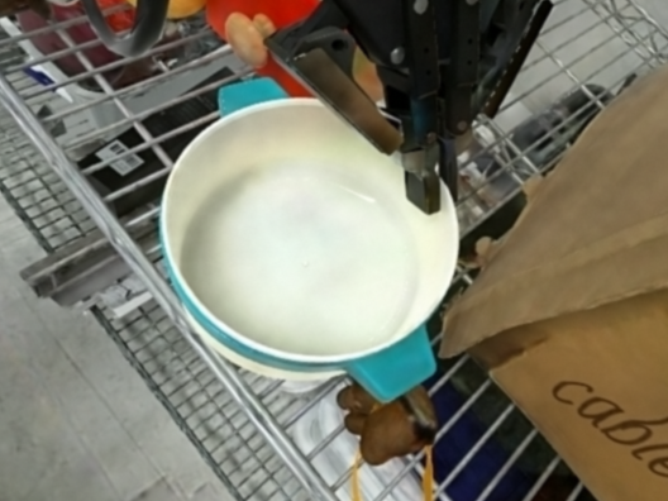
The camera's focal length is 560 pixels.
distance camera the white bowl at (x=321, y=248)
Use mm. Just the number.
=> 302
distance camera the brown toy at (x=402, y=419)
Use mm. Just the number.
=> 278
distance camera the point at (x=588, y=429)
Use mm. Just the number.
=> 278
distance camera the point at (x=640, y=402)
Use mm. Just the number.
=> 233
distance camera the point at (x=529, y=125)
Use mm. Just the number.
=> 908
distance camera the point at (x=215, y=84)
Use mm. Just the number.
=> 383
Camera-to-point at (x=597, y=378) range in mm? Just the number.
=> 247
